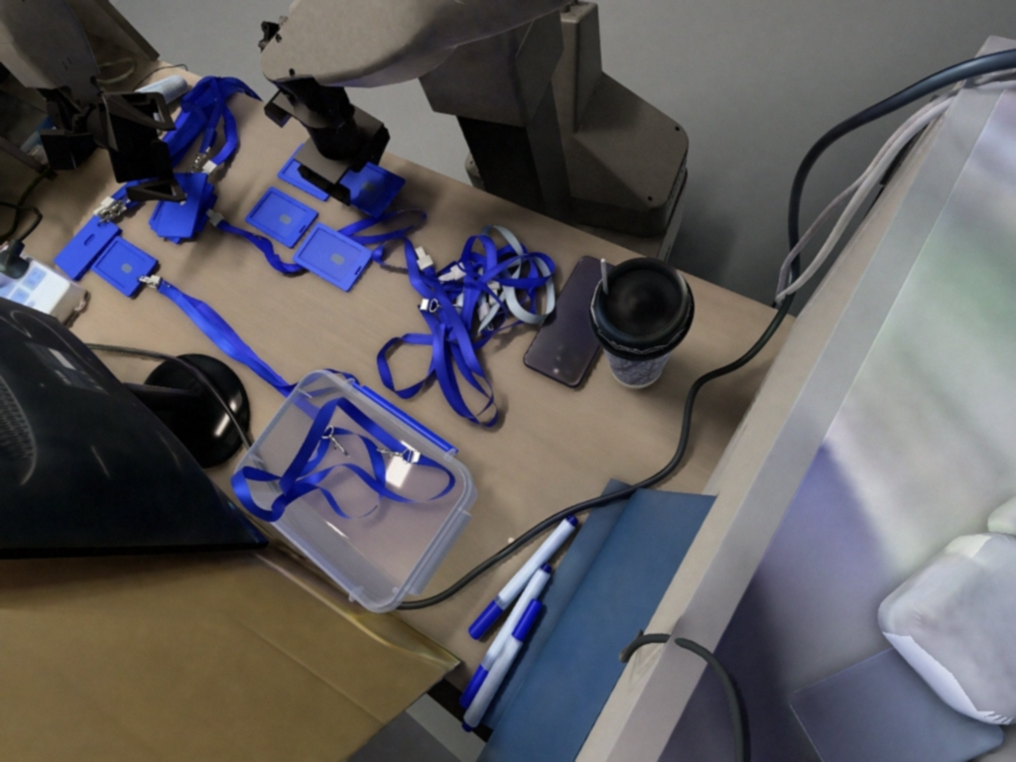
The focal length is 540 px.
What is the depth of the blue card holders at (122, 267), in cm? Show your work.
Actual size ≈ 6.9 cm
Endpoints: (110, 284), (136, 248)
Size in pixels = √((136 − 110)² + (284 − 248)²) = 44 px
Distance = focal length × actual size ÷ size in pixels = 540 × 6.9 ÷ 44 = 84.7 cm
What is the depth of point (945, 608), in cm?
19.1
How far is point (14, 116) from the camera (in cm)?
98.2
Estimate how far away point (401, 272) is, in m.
0.744
